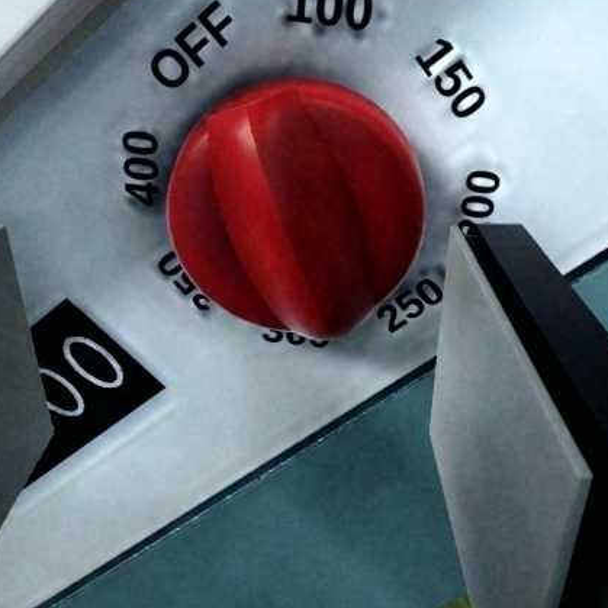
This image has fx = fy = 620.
Prompt: Checking: how far is the red stove knob at <259, 189> from my camera right now? (Unit: cm)
Response: About 7.9 cm.

Prompt: Is the spot at <105, 588> located more distant from the camera compared to the spot at <166, 67>?
Response: Yes.

Prompt: How far away from the viewer does the spot at <286, 205> sit? (Unit: cm)
Response: About 7.9 cm.

Prompt: Say the depth of the spot at <270, 198>. (Unit: cm)
Response: About 7.9 cm.

Prompt: Looking at this photo, would you say the spot at <362, 450> is nearer to the camera than the spot at <395, 215>?
Response: No.

Prompt: I'd like the distance from the camera to the spot at <369, 543>. (Unit: cm)
Response: About 13.4 cm.

